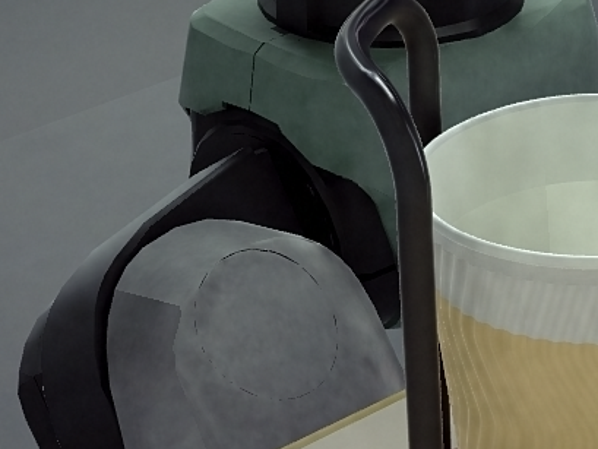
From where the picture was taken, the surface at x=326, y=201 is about 35.5 inches away.
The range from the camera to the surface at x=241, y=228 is 34.1 inches.
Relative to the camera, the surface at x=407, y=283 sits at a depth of 18.3 inches.
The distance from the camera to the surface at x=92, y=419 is 33.9 inches.
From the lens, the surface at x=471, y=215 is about 20.5 inches away.
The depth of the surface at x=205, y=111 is 36.7 inches.
